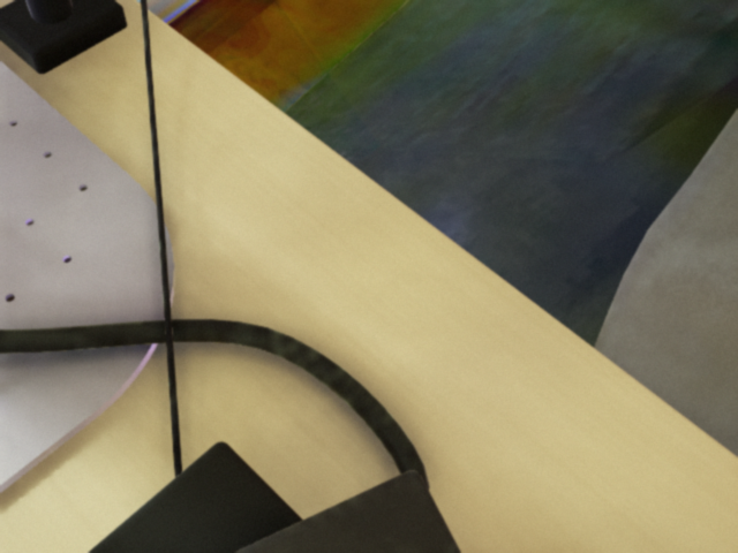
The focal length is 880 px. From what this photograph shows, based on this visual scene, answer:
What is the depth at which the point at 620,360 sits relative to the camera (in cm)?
112.2

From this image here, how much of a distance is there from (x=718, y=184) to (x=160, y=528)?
83.6 centimetres

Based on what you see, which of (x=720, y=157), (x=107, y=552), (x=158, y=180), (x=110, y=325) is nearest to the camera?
(x=107, y=552)

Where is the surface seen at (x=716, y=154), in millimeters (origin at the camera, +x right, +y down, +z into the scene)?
(414, -145, 1051)

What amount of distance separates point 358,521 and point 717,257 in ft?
2.464

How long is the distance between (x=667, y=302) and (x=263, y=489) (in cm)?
74.5

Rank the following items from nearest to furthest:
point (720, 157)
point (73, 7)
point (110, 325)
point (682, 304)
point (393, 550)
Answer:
1. point (393, 550)
2. point (110, 325)
3. point (73, 7)
4. point (682, 304)
5. point (720, 157)

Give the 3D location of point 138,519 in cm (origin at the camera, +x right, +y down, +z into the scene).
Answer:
(-9.0, 9.5, 34.4)

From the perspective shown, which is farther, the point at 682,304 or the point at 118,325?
the point at 682,304

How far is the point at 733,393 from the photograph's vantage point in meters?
1.027

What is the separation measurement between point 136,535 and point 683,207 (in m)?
0.810

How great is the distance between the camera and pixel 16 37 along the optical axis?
60.3cm

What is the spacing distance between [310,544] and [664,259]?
75.8cm

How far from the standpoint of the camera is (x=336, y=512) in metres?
0.309

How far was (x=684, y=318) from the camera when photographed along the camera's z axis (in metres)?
0.992

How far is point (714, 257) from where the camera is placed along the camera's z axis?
94.9 cm

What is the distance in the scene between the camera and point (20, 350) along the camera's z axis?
0.464m

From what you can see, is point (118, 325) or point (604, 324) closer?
point (118, 325)

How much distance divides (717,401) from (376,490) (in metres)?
0.854

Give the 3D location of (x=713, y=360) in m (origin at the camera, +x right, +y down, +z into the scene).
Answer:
(0.394, 0.096, 1.009)

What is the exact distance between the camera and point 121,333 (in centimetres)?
47.1

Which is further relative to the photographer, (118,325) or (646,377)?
(646,377)

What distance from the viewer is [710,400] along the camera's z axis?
106.3cm
